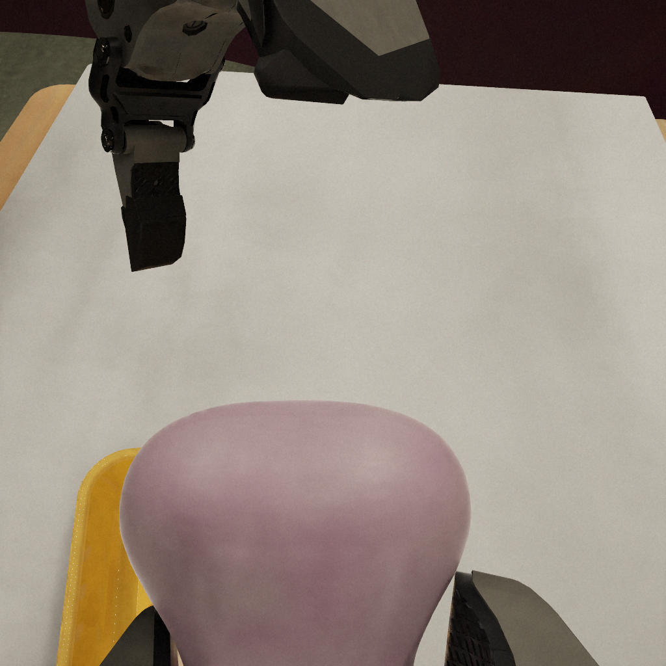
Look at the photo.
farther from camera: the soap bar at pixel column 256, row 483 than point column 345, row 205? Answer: No
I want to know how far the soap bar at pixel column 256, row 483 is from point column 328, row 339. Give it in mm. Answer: Roughly 323 millimetres
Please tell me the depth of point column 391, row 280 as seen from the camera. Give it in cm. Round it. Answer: Roughly 44 centimetres
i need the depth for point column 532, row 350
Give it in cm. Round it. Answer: Roughly 41 centimetres
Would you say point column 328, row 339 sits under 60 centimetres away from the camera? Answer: Yes
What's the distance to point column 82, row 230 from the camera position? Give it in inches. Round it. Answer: Roughly 18 inches
